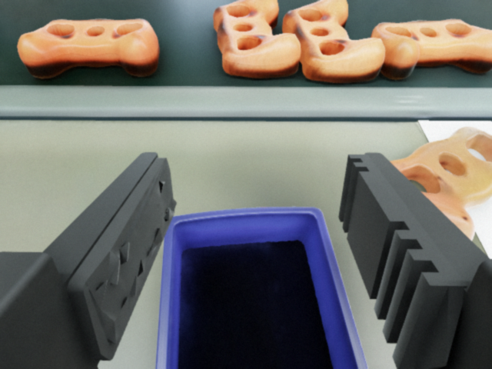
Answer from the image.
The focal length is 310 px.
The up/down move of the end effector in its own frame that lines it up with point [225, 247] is 10.5 cm down.
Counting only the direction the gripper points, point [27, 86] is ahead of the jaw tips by 27.2 cm.
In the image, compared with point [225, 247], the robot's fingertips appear higher.
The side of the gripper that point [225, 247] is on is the left.
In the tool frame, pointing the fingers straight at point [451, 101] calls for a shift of 20.8 cm to the right and 5.0 cm down.
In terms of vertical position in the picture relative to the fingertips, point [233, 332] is further down.
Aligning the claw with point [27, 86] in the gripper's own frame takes 24.8 cm to the left and 3.5 cm down.
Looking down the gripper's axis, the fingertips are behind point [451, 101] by 28.2 cm.
